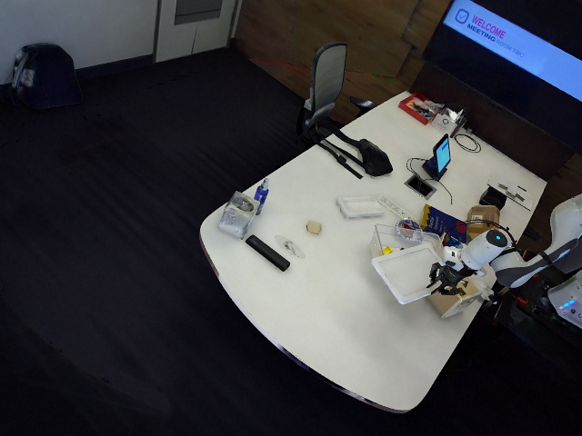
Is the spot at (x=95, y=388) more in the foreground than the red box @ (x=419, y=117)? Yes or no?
Yes.
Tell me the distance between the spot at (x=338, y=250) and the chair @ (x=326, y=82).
141 cm.
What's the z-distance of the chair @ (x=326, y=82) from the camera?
284 cm.
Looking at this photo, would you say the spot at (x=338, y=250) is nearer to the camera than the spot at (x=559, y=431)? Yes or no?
Yes.
